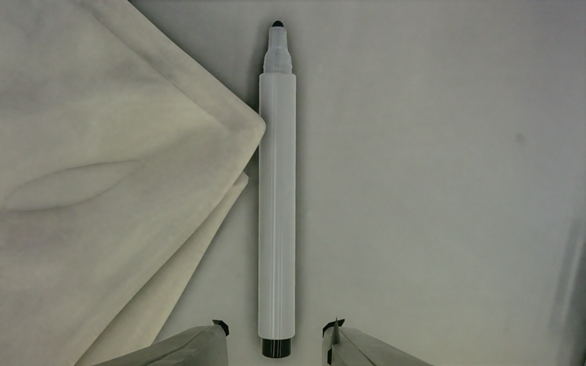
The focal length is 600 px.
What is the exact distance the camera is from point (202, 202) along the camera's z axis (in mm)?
134

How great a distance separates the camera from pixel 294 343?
159mm

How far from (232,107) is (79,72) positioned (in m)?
0.04

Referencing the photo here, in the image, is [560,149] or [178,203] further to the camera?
[560,149]

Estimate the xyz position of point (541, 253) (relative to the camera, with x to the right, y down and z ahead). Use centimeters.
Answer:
(6.5, 1.8, 15.8)

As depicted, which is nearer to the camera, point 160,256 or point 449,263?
point 160,256

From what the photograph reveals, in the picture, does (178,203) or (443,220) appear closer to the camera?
(178,203)

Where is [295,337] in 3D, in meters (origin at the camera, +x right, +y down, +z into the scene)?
(0.001, 0.041, 0.159)

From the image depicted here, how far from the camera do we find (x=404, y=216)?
158 mm

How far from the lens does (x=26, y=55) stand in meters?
0.14

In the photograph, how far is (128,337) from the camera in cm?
14.9

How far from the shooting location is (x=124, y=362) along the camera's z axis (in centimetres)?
5.9

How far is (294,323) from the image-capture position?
0.500 feet

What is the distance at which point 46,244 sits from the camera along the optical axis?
136mm

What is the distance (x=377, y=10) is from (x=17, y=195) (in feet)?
0.33

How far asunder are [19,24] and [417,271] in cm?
11.5
